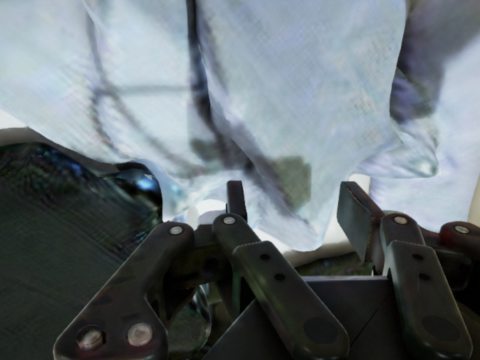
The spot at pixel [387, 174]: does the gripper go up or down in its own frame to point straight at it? down
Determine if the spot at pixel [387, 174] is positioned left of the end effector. No
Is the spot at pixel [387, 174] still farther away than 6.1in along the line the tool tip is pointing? No
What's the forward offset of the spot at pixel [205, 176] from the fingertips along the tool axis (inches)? 1.5
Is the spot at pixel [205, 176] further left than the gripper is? Yes
